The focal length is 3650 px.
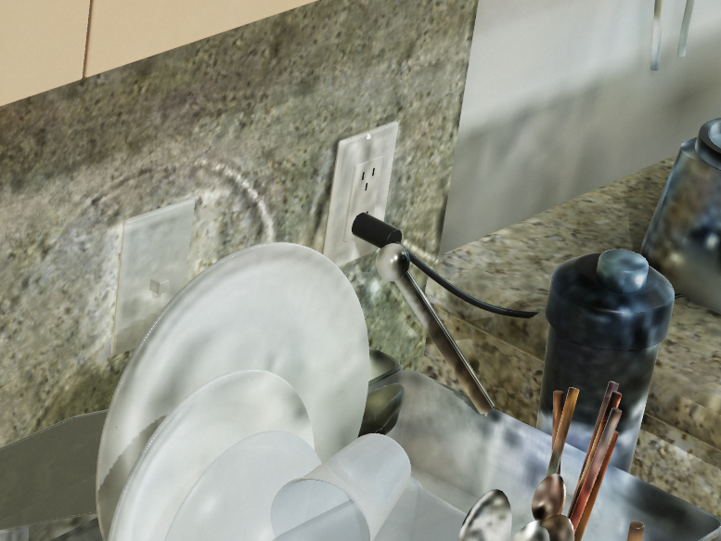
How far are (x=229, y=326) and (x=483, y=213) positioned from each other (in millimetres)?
520

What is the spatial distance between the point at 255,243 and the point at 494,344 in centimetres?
28.9

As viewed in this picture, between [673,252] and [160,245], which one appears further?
[673,252]

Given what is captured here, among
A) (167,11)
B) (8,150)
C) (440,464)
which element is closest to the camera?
(167,11)

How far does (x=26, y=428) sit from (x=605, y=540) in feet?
1.495

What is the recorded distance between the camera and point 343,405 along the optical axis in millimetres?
2640

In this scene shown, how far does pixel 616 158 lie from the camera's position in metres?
3.147

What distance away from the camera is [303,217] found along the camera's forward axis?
2.776m

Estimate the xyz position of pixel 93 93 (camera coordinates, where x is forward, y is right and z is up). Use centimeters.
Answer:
(251.8, -18.4, 12.2)

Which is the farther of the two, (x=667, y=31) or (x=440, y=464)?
(x=667, y=31)

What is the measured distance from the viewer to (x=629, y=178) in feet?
10.325

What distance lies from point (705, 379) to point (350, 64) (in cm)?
37.5

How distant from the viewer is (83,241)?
257.4cm

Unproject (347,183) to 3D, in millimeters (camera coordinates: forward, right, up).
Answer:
(2793, -10, 67)

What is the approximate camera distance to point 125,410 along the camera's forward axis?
8.081ft

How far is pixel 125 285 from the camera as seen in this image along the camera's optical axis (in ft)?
8.604

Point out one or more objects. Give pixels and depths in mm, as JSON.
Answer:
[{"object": "translucent cylinder", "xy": [341, 476], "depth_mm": 2355}]

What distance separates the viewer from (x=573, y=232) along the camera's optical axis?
303.7cm
